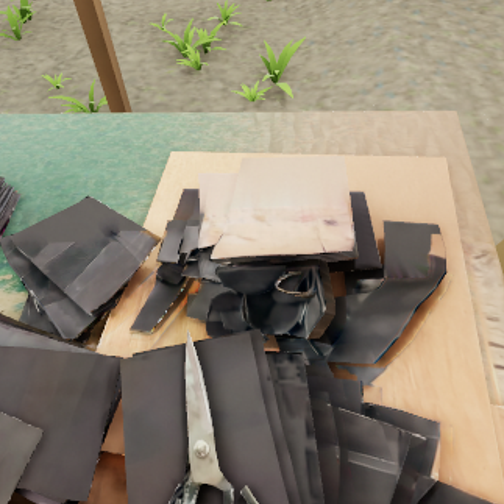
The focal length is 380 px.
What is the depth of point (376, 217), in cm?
55.8
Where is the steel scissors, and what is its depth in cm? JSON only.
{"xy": [197, 459], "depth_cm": 31.7}
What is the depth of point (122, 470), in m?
0.408
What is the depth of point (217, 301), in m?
0.437
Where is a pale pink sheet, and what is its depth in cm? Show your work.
Position in the image: (292, 195)
Endpoints: (199, 209), (350, 202)
Apparent size = √((350 - 199)² + (209 - 202)²) = 151 px
Actual size ≈ 16.2 cm
Distance from the camera = focal length · actual size / apparent size = 380 · 16.2 / 151 = 40.8 cm
